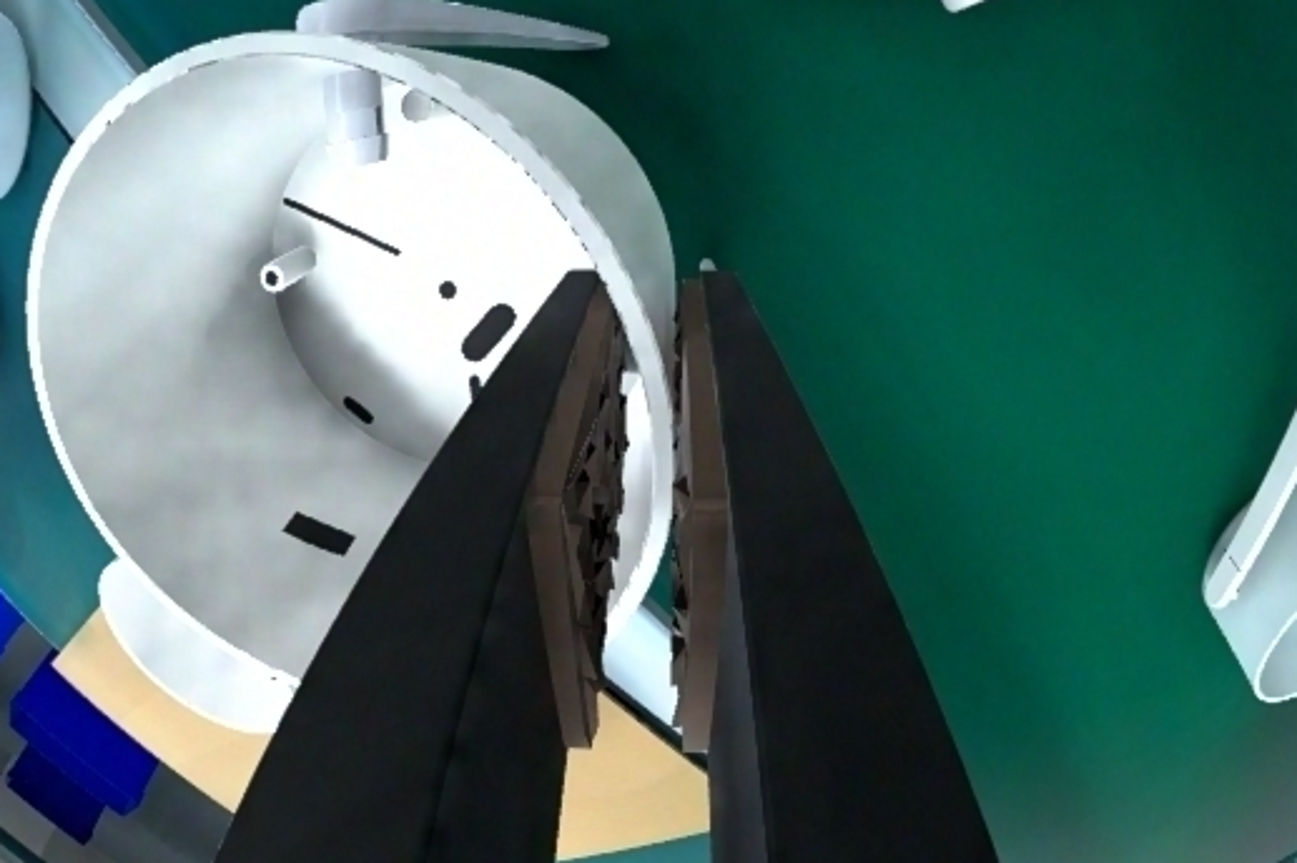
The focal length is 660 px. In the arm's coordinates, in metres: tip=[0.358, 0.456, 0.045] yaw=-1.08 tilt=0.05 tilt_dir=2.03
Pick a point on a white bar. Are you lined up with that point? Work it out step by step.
White bar: pixel (485, 28)
Going straight down, the gripper lands at: (656, 343)
Error right in the image ≈ -0.030 m
Error up in the image ≈ 0.047 m
Image right, in the arm's axes = (cos(yaw), sin(yaw)) = (cos(-1.08), sin(-1.08)) = (0.471, -0.882)
Image up, in the arm's axes = (-sin(yaw), cos(yaw)) = (0.882, 0.471)
Move = error right × image right + error up × image up = -0.030 × (0.471, -0.882) + 0.047 × (0.882, 0.471) = (0.027, 0.049) m
Goal = tip + move = (0.358, 0.456) + (0.027, 0.049) = (0.385, 0.505) m
Length of the move = √(0.027² + 0.049²) = 0.056 m
Lined up (within 0.02 m)? 0.056 ≥ 0.02, so no
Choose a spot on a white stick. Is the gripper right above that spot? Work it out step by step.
White stick: pixel (1265, 505)
Going straight down, the gripper lands at: (656, 343)
Error right in the image ≈ 0.225 m
Error up in the image ≈ -0.071 m
Image right, in the arm's axes = (cos(yaw), sin(yaw)) = (cos(-1.08), sin(-1.08)) = (0.471, -0.882)
Image up, in the arm's axes = (-sin(yaw), cos(yaw)) = (0.882, 0.471)
Move = error right × image right + error up × image up = 0.225 × (0.471, -0.882) + (-0.071) × (0.882, 0.471) = (0.043, -0.232) m
Goal = tip + move = (0.358, 0.456) + (0.043, -0.232) = (0.401, 0.224) m
Length of the move = √(0.043² + (-0.232)²) = 0.236 m
Lined up (within 0.02 m)? 0.236 ≥ 0.02, so no
